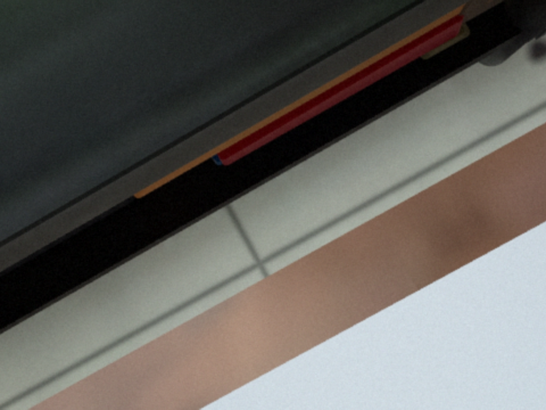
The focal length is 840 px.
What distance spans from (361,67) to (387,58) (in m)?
0.028

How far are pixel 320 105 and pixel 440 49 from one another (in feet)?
0.462

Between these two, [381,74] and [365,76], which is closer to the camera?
[365,76]

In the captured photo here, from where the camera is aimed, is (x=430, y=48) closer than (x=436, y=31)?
No

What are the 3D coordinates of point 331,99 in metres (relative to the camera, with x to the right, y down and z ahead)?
(0.039, -0.070, 0.560)

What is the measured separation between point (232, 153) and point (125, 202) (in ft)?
0.485

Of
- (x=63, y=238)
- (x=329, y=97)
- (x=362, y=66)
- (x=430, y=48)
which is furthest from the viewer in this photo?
(x=63, y=238)

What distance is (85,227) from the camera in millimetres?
690

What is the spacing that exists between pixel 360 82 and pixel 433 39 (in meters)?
0.055

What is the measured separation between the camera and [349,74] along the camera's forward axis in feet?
1.689

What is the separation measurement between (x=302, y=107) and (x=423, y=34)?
0.089 meters

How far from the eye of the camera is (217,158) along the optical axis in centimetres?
60.0

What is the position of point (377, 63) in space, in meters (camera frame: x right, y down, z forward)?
(0.066, -0.090, 0.533)

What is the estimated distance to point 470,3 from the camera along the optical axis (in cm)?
49.0

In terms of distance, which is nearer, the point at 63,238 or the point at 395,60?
the point at 395,60

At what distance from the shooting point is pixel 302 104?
1.734 feet

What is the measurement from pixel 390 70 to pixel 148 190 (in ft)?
0.610

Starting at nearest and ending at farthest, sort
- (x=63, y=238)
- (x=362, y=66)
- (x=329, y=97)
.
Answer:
(x=362, y=66)
(x=329, y=97)
(x=63, y=238)

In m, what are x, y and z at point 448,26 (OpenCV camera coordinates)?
(0.110, -0.111, 0.524)

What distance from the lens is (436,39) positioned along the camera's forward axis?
1.799 feet

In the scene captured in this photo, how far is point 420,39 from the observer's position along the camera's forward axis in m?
0.526

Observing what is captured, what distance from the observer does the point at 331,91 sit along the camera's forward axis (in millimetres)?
541

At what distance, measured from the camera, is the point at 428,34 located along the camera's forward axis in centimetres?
52.5
